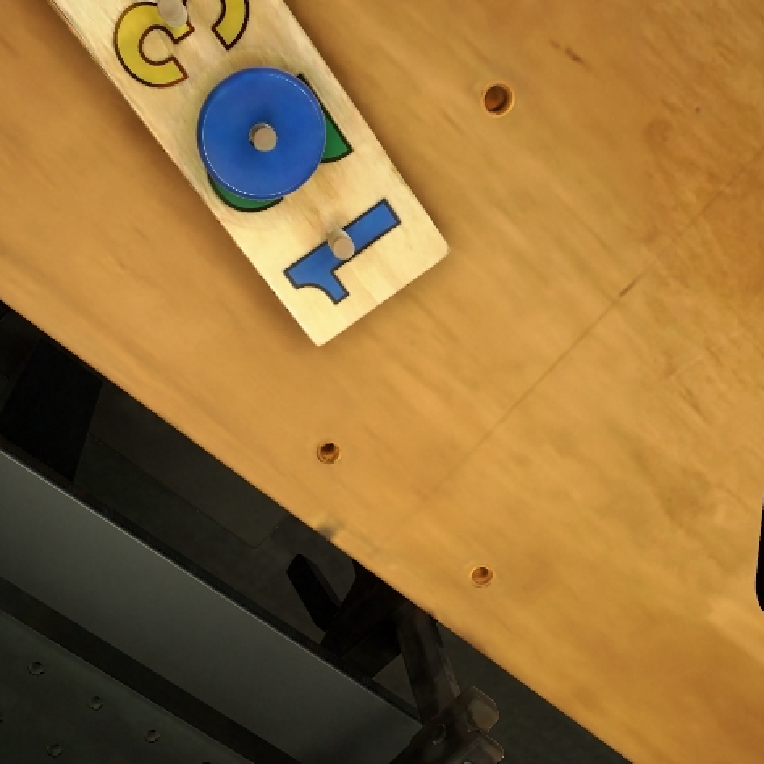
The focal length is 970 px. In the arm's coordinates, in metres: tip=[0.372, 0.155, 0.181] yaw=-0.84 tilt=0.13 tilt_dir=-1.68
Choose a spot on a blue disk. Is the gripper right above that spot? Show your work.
Blue disk: pixel (270, 180)
Going straight down, the gripper lands at: (268, 200)
Offset right in the image ≈ 0.000 m
Offset up in the image ≈ 0.006 m
Image right, in the arm's axes = (cos(yaw), sin(yaw)) = (cos(-0.84), sin(-0.84)) = (0.667, -0.745)
Image up, in the arm's axes = (-sin(yaw), cos(yaw)) = (0.745, 0.667)
Move = offset right × image right + offset up × image up = 0.000 × (0.667, -0.745) + 0.006 × (0.745, 0.667) = (0.004, 0.004) m
New position = tip + move = (0.372, 0.155) + (0.004, 0.004) = (0.376, 0.159) m
Length of the move = √(0.004² + 0.004²) = 0.006 m
Lined up (within 0.02 m)? 0.006 < 0.02, so yes
